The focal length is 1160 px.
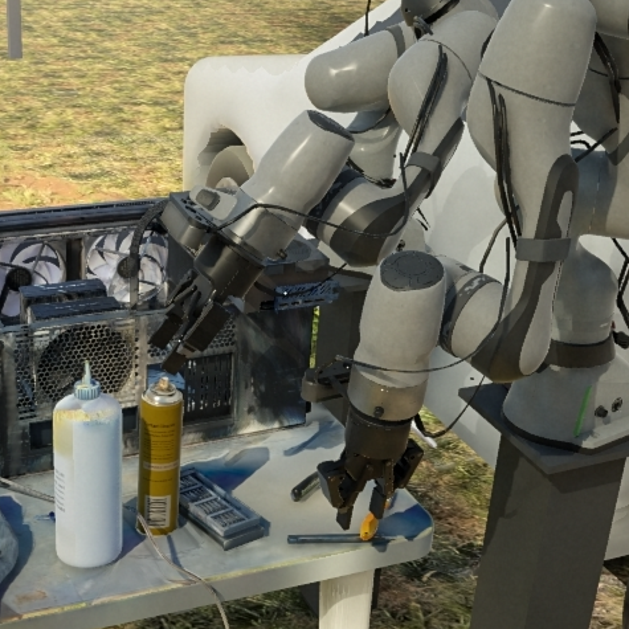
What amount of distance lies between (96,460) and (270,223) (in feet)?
1.140

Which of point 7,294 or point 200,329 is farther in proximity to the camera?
point 7,294

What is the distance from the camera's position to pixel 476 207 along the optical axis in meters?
2.457

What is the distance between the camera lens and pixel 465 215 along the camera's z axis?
8.200 feet

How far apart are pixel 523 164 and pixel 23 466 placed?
837 millimetres

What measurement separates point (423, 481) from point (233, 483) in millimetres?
1444

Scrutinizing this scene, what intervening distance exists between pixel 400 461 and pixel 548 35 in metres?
0.541

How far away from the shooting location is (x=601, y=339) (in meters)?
1.546

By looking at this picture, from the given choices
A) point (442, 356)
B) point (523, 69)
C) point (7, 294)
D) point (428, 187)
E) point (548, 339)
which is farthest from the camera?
point (442, 356)

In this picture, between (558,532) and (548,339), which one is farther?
(558,532)

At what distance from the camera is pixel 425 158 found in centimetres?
146.7

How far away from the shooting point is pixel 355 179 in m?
1.436

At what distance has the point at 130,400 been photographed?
165.3 cm

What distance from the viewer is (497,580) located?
1.786m

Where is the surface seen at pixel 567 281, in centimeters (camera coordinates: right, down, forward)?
(32.9, -4.3, 150.2)

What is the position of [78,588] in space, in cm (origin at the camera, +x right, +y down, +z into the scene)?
(-28.3, 32.9, 138.9)

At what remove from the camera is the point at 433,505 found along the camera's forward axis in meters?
2.917

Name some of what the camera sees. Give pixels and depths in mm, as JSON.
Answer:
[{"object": "white squeeze bottle", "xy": [76, 513], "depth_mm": 1390}, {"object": "spray can", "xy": [151, 495], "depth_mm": 1476}, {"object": "grey bit tray", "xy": [199, 499], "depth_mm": 1550}]
